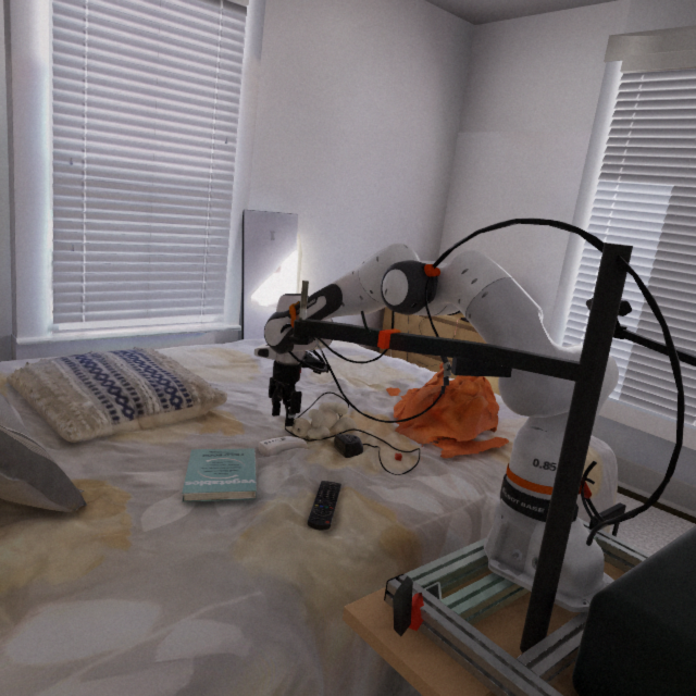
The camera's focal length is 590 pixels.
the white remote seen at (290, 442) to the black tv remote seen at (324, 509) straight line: 0.37m
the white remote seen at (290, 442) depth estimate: 1.62m
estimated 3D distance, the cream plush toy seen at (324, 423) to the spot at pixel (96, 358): 0.73m
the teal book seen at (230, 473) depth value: 1.39m
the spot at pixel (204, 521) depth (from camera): 1.23m
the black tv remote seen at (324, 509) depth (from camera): 1.28m
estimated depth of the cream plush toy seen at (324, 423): 1.75m
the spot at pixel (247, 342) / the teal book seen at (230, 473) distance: 1.29m
